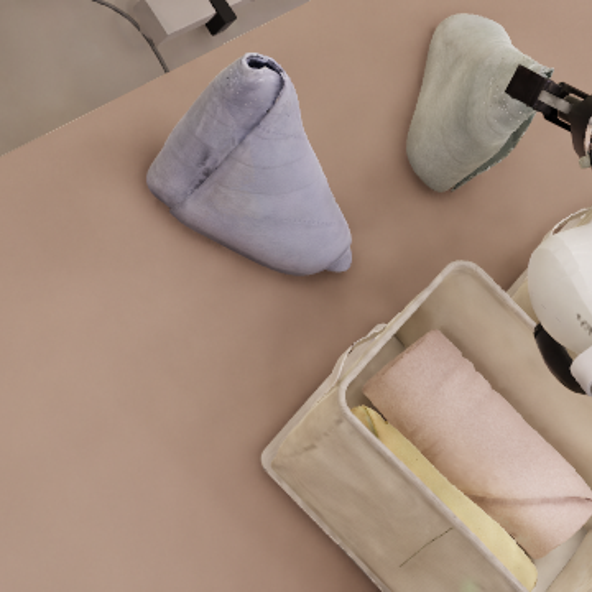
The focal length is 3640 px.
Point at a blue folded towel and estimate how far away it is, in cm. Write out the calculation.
Pixel: (280, 203)
Opposite edges: (169, 211), (315, 154)
Apparent span = √((315 − 169)² + (211 − 154)²) = 157 px
Physical span ≈ 14.0 cm
Distance from the camera = focal length × physical span / apparent span = 3640 × 14.0 / 157 = 324.6 cm
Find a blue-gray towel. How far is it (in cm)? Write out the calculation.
Pixel: (464, 58)
Opposite edges: (435, 190), (503, 29)
Apparent span = √((503 − 435)² + (190 − 29)²) = 175 px
Physical span ≈ 16.2 cm
Distance from the camera = focal length × physical span / apparent span = 3640 × 16.2 / 175 = 337.0 cm
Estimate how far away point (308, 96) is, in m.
3.306
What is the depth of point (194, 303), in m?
3.142
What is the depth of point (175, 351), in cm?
311.0
